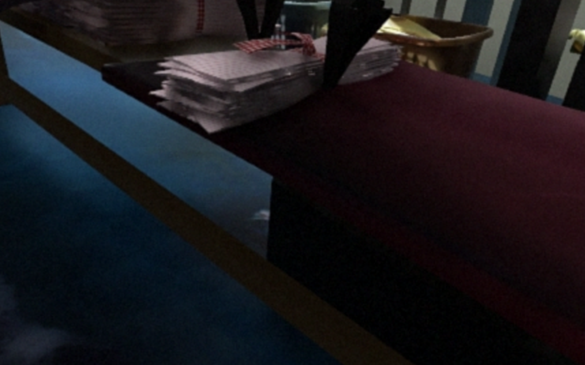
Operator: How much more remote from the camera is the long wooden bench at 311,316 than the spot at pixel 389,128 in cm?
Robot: 21.4
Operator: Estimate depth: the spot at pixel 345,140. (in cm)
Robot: 28.0
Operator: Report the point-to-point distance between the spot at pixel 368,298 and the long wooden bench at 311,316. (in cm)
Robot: 7.2
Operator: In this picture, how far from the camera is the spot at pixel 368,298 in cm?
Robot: 52.0
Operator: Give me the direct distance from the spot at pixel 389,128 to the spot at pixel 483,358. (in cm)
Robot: 26.7
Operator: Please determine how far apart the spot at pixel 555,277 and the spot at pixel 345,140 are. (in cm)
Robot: 14.9
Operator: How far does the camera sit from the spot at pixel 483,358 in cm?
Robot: 41.2
